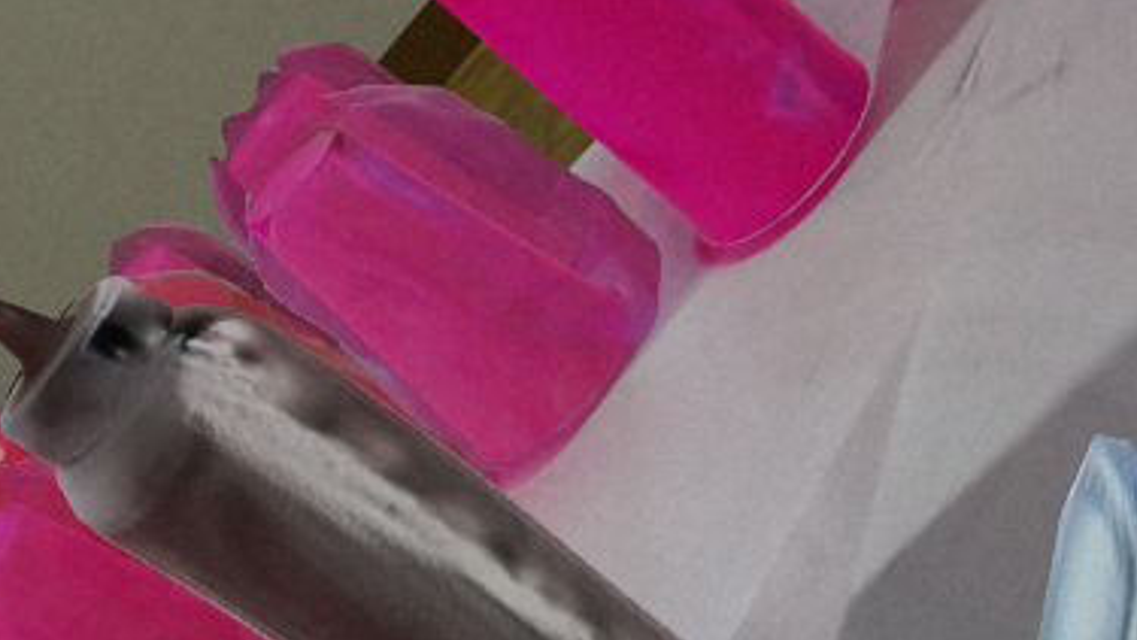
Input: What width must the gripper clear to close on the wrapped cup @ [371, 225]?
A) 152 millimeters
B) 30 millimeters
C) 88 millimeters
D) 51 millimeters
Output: C
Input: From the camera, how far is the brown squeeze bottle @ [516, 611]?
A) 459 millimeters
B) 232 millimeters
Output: A
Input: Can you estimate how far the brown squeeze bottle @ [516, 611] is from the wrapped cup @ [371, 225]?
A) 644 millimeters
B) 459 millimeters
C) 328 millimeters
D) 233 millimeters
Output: D
